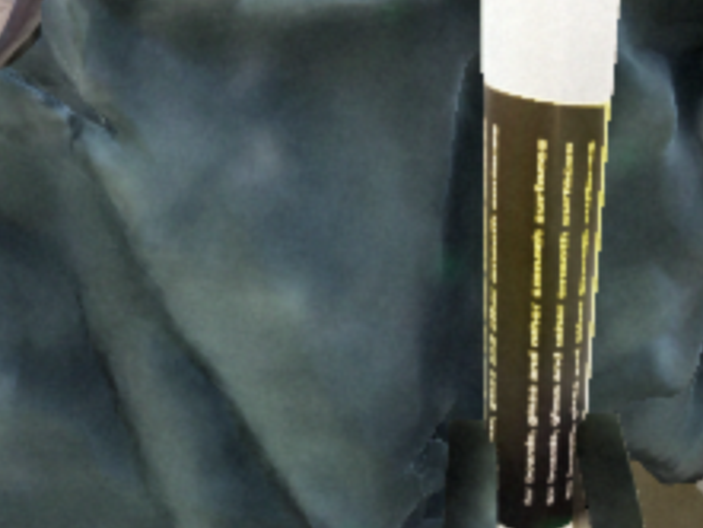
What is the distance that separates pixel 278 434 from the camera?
0.531 ft

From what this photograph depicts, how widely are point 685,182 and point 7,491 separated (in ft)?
0.413

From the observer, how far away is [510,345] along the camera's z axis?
0.122 metres

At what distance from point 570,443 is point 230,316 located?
5.6 cm

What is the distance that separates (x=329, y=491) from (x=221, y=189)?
0.204 feet

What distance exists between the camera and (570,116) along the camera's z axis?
107mm

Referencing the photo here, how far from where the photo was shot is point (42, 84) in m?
0.134

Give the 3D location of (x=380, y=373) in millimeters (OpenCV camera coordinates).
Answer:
(5, 18, 155)

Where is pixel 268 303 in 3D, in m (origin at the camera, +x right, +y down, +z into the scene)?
(-0.012, 0.006, 0.145)

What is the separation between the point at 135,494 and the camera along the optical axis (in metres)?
0.168

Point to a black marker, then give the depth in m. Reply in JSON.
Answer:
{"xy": [548, 97], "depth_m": 0.105}

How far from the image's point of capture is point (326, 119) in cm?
14.0

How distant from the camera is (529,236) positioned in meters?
0.114

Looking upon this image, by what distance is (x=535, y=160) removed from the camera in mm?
109
